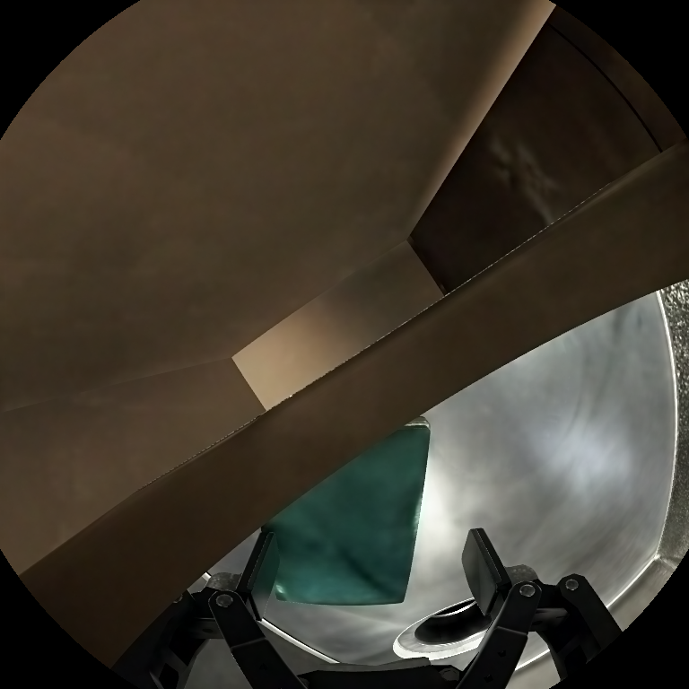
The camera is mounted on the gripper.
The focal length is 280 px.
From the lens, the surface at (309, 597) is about 108 millimetres away.
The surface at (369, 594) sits 107 millimetres from the camera.
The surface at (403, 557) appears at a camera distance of 105 millimetres.
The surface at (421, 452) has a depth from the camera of 103 millimetres.
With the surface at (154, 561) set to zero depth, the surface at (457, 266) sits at 541 millimetres.
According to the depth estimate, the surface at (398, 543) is 105 millimetres from the camera.
